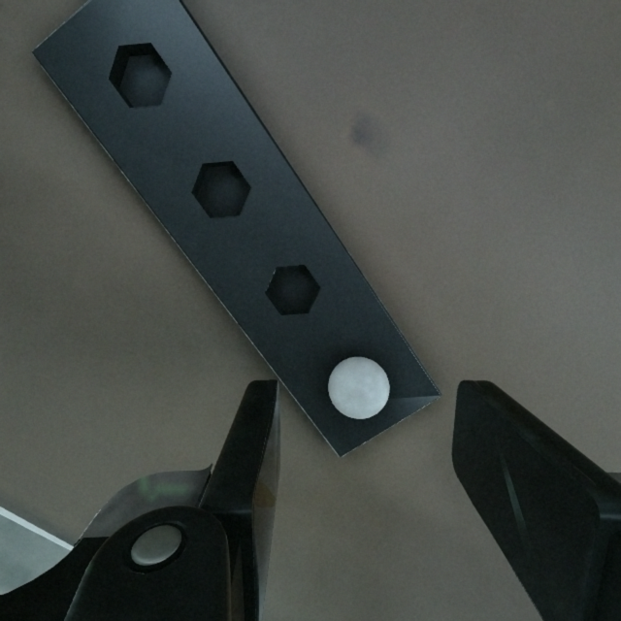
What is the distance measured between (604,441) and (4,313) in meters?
0.234

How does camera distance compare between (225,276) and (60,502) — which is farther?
(60,502)

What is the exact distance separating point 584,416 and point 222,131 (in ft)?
0.546

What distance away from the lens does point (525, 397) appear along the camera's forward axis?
13.1 cm

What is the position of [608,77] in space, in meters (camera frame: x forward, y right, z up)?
(0.108, 0.094, 0.074)

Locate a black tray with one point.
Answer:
(303, 296)

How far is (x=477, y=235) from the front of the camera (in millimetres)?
118

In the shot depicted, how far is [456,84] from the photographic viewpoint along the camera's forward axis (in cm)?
10.8

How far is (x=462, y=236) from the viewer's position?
4.64 inches

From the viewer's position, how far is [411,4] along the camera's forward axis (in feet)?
0.339

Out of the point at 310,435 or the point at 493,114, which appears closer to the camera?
the point at 493,114

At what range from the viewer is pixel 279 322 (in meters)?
0.113

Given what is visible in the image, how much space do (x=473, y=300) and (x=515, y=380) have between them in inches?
1.44

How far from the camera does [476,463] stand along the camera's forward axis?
6.5 centimetres

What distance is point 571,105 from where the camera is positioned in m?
0.109

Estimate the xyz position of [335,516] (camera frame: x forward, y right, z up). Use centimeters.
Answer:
(14.2, 1.0, -8.6)

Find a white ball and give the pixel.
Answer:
(363, 377)

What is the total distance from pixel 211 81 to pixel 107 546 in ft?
0.364

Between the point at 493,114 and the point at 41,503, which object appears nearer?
the point at 493,114
